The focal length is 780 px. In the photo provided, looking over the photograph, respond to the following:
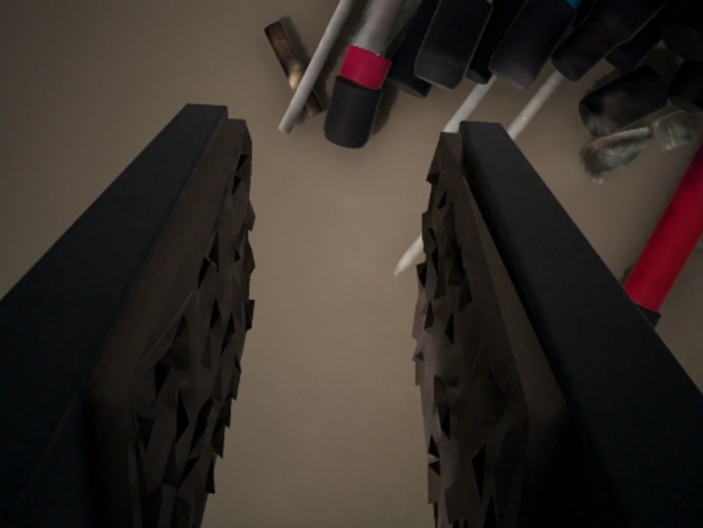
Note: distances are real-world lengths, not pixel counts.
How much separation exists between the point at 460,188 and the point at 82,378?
37 millimetres

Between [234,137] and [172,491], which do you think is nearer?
[172,491]

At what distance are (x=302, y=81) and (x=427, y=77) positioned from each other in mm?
29

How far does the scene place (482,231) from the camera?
5.5 cm

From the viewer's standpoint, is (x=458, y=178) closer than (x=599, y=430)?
No

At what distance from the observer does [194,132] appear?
2.68 inches

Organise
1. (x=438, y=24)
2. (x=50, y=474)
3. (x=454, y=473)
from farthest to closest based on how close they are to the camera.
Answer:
(x=438, y=24) > (x=454, y=473) > (x=50, y=474)

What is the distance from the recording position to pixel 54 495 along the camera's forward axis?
33mm

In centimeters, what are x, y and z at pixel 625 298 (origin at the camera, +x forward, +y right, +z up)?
(4.6, 1.6, -0.2)

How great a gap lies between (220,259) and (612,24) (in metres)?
0.127

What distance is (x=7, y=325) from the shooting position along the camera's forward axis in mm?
39

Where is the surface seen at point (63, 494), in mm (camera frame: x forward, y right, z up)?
(34, -13, -10)

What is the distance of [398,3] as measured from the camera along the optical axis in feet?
0.541

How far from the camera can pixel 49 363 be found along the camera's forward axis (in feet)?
0.120

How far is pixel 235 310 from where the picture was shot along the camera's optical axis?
0.072 metres

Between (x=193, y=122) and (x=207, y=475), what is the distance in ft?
0.102

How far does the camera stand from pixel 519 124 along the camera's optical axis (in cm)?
17.6
